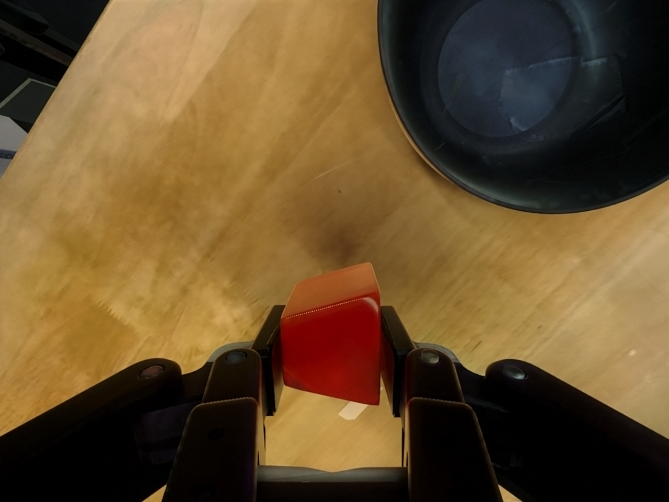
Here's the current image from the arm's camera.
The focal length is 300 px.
[request] From the camera's point of view, is the spot at pixel (548,104) or the red block near (313,361) farther away? Tell me briefly.
[reply] Probably the spot at pixel (548,104).
[request] The spot at pixel (638,386) or the spot at pixel (534,2): which one is farther away from the camera? Tell me briefly.
[reply] My answer is the spot at pixel (638,386).
[request] Does the spot at pixel (360,221) lie beyond 50cm of the camera?
[reply] No.
